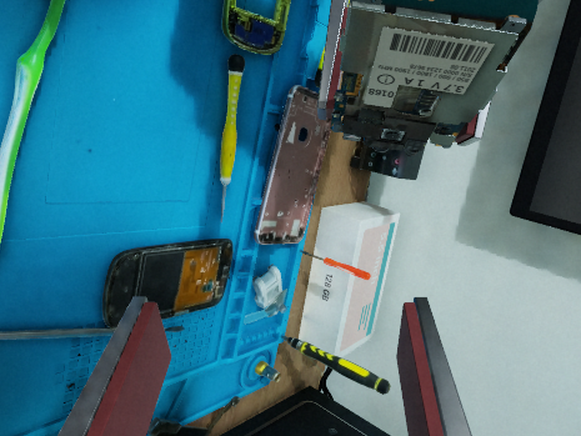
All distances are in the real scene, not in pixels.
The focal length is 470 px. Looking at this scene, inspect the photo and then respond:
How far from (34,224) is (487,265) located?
43.2 centimetres

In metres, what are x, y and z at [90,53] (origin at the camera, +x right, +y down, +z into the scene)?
(-0.110, -0.092, 0.267)

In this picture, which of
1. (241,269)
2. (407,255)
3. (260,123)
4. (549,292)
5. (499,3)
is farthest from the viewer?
(407,255)

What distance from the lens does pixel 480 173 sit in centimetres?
50.6

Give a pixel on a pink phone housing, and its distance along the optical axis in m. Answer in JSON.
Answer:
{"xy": [301, 105], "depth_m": 0.400}

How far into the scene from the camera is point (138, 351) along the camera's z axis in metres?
0.12

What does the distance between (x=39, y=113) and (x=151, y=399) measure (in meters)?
0.19

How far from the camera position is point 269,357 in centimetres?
49.3

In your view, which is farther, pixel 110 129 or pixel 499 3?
pixel 110 129

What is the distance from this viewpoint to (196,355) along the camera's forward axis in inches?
16.10

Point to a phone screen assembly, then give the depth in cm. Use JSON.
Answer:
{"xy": [180, 279], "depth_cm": 36.0}

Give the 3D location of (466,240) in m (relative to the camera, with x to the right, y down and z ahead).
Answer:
(0.200, 0.025, 0.520)

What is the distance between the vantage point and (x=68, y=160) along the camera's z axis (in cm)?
27.6

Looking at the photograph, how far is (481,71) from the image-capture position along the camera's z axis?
14.7cm

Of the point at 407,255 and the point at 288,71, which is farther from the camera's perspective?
the point at 407,255

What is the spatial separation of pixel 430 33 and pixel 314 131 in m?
0.29

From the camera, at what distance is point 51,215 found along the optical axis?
0.28 meters

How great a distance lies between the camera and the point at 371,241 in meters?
0.49

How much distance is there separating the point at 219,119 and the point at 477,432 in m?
0.45
